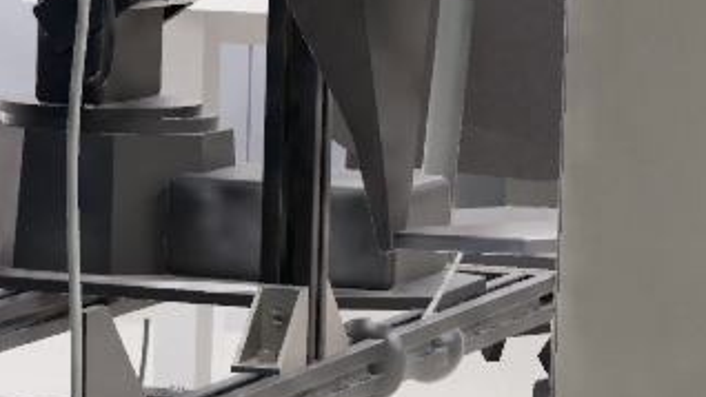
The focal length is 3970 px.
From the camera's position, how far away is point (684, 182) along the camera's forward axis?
0.67m

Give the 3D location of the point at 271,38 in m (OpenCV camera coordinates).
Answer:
(-0.029, -0.058, 1.435)

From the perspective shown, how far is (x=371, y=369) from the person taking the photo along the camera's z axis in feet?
4.98

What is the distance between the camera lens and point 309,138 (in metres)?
1.43

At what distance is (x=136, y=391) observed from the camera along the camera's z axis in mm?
1285

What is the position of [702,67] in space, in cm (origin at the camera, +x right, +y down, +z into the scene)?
(5.8, -2.2, 66.3)

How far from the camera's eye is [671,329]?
2.194 feet

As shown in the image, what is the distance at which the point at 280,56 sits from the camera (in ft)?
4.71

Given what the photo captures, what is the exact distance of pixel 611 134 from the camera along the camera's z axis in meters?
0.67

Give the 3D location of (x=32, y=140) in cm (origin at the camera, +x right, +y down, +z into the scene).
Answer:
(-13.3, -2.4, 165.0)

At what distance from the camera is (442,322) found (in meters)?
1.59

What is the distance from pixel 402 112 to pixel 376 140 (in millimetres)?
24

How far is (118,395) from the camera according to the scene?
126.9 cm
